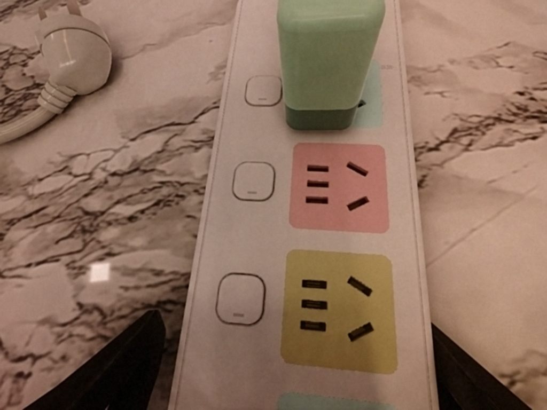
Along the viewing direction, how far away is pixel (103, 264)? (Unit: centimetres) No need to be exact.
13 centimetres
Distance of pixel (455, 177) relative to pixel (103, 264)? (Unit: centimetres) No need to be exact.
17 centimetres
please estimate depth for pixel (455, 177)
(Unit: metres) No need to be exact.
0.13 metres
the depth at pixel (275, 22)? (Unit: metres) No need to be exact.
0.12 metres
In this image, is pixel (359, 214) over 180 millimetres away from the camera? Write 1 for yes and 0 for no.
0
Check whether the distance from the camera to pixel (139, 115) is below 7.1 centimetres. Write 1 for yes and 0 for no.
0
